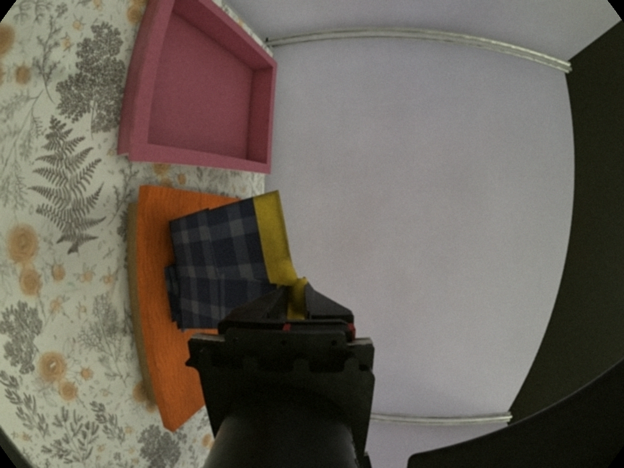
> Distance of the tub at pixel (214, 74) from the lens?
about 415 millimeters
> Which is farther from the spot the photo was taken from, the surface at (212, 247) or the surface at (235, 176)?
the surface at (235, 176)
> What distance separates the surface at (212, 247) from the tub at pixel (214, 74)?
about 383 millimeters
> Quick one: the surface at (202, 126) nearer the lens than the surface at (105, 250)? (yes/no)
no
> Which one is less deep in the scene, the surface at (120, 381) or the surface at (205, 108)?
the surface at (120, 381)
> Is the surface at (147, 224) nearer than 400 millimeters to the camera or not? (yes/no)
yes
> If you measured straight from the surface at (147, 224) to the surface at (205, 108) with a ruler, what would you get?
about 270 millimeters
